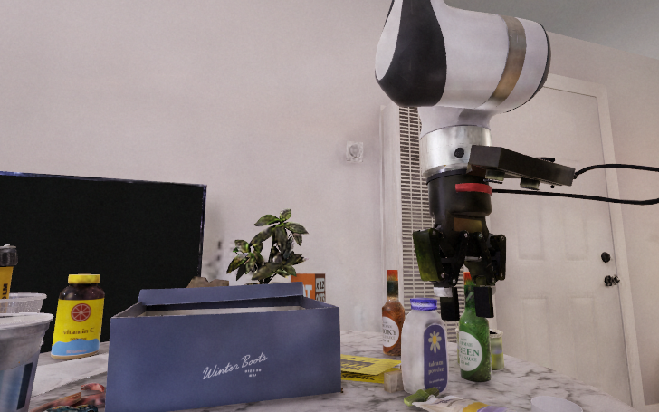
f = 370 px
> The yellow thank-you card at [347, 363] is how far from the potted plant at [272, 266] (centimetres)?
roughly 62.5cm
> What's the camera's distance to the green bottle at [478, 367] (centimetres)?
roughly 59.7cm
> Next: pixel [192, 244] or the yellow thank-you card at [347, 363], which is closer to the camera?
the yellow thank-you card at [347, 363]
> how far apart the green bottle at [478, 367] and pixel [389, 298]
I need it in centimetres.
roughly 23.7cm
